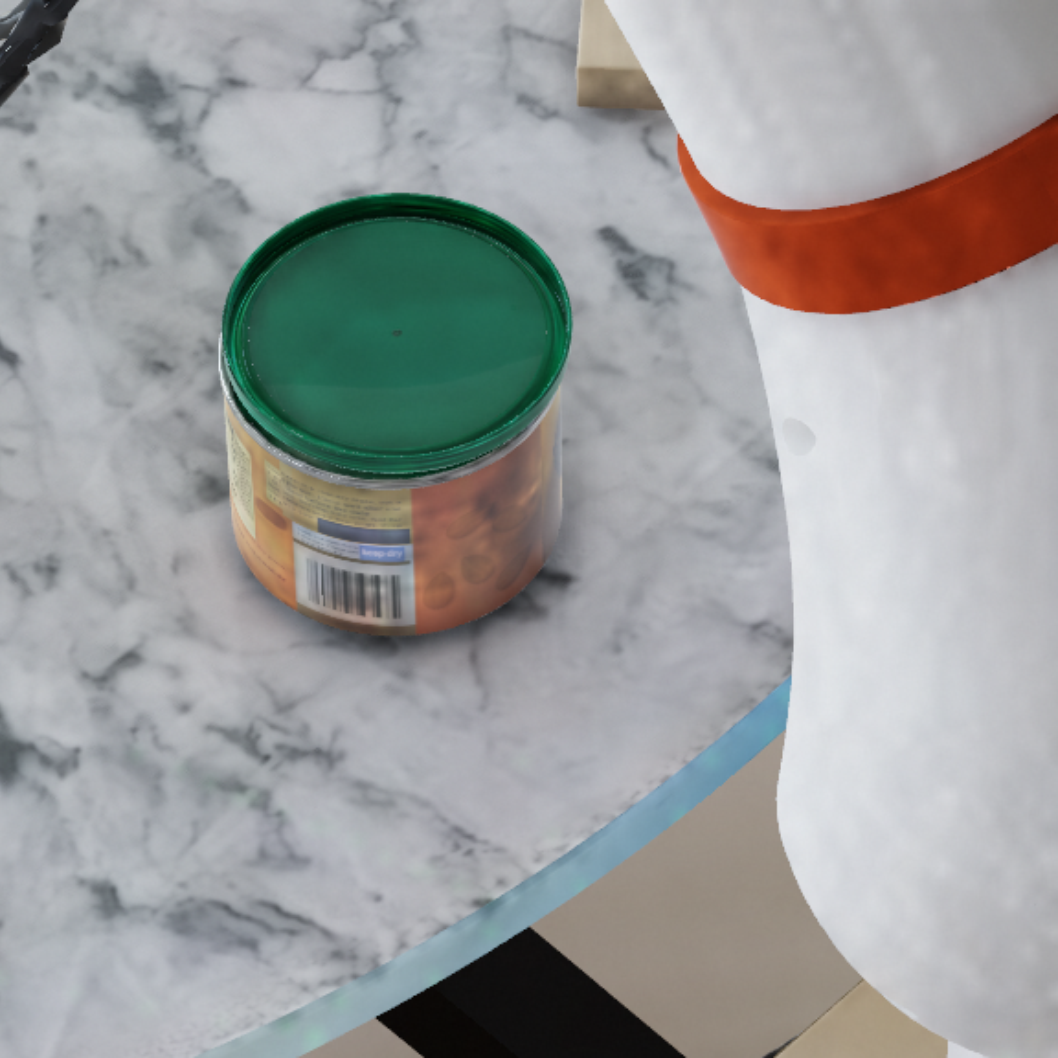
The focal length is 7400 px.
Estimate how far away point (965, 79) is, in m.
1.294
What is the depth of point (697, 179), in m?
1.349
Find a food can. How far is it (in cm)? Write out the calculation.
Pixel: (438, 375)
Edge pixels: (220, 333), (572, 333)
Size in the image = 572 − 220 = 352 px
Actual size ≈ 8.7 cm
Distance = focal length × actual size / size in the image = 7400 × 8.7 / 352 = 182.9 cm
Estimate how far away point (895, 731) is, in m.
1.326
